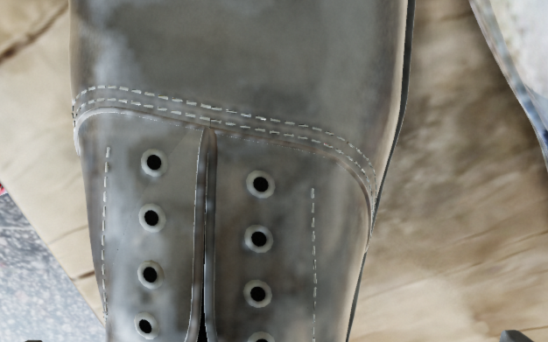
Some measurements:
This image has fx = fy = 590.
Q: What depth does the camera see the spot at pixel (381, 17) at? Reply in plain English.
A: Roughly 5.8 inches from the viewpoint.
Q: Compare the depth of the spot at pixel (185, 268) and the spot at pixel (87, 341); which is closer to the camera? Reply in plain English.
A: The spot at pixel (185, 268) is nearer the lens.
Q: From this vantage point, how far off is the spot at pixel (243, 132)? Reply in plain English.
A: Estimated at 5.7 inches.
